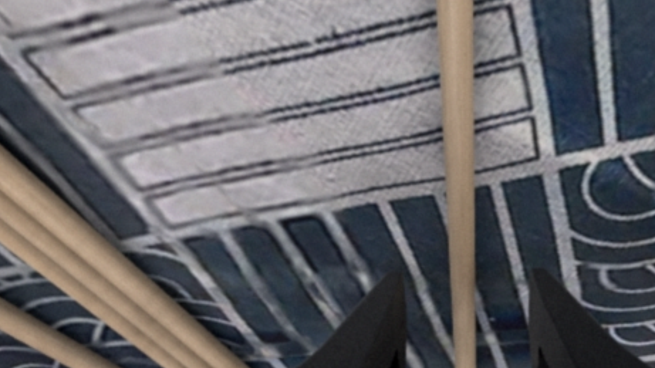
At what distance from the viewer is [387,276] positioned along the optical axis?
0.11m

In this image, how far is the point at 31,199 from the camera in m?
0.12

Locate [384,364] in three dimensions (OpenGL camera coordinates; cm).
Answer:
(0.9, -2.7, -8.9)

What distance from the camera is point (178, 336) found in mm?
145

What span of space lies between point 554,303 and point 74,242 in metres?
0.09

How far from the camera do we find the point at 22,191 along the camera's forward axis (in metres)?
0.12

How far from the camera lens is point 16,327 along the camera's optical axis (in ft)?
0.49

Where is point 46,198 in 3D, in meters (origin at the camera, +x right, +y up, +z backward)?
(-0.047, -0.002, -0.120)

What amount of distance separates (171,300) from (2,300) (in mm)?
36

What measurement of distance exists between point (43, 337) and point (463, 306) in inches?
3.76

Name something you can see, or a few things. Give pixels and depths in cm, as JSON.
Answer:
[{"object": "beige chopstick", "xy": [459, 195], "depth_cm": 10.2}]

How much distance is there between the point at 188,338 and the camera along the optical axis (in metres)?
0.14

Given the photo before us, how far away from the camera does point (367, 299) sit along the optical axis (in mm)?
97

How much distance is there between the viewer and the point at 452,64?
0.08 metres
